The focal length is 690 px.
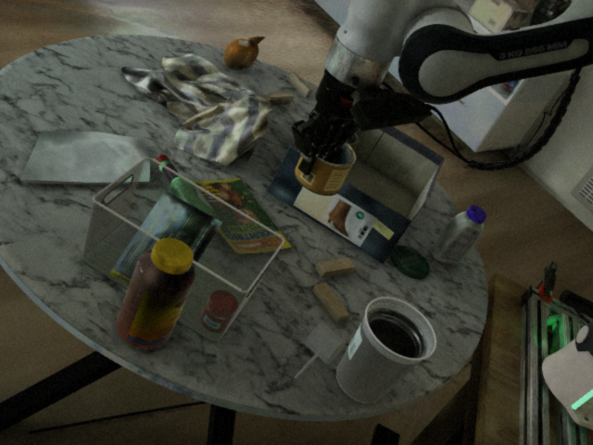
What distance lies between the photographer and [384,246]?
1.321 metres

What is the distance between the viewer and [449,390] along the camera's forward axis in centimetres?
226.4

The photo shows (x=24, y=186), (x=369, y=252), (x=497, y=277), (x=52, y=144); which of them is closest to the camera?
(x=24, y=186)

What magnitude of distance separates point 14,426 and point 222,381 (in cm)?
85.9

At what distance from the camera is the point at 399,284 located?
1.319m

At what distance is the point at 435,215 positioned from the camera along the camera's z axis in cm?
156.0

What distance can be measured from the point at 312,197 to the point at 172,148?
288 millimetres

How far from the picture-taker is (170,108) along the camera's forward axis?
4.703 ft

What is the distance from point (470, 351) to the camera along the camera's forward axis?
1.254 m

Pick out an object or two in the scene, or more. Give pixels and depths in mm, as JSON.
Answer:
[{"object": "flat sheet", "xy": [76, 152], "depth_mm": 1209}, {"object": "plastic scoop", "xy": [332, 347], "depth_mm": 1066}, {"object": "striped cloth", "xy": [218, 127], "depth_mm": 1408}, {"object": "large plastic tub", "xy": [376, 365], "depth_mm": 997}, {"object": "green round lid", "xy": [410, 261], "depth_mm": 1376}, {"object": "jar", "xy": [151, 300], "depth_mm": 910}]

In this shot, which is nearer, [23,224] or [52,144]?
[23,224]

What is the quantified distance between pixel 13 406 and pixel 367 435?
964 millimetres

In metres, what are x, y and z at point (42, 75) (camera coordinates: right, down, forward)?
(-0.494, -0.285, 1.356)

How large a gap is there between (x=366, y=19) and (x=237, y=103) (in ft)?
1.825

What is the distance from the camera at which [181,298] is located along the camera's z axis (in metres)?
0.924

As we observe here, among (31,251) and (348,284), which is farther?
(348,284)

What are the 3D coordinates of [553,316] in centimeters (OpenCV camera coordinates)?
(53.6, 19.6, 143.4)

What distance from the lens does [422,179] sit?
1562mm
